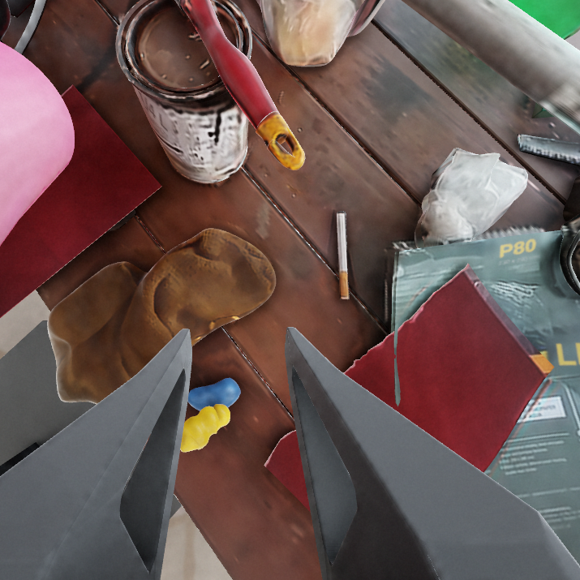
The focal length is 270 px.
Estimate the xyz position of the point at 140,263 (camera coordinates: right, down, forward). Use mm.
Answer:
(-141, -28, 218)

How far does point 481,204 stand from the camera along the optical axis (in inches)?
9.77

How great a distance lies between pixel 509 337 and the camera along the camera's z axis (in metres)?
0.263

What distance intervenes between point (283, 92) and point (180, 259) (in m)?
0.206

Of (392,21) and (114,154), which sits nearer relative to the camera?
(114,154)

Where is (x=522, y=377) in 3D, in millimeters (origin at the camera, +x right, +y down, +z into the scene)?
(179, 64, 270)

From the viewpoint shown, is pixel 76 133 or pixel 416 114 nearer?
pixel 76 133

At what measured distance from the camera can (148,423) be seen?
6.1cm

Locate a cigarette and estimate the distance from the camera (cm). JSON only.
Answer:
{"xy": [340, 225], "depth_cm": 25.1}

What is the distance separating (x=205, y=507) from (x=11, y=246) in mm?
275

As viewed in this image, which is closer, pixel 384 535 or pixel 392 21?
pixel 384 535

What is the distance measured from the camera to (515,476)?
0.880ft

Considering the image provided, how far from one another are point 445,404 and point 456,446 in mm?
32

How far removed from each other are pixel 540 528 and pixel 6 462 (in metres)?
0.908

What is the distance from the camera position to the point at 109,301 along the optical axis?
19.8 cm

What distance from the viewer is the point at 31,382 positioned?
62.1 centimetres

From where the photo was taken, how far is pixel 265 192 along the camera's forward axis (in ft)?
0.814

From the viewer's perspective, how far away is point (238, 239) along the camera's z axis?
0.220 metres
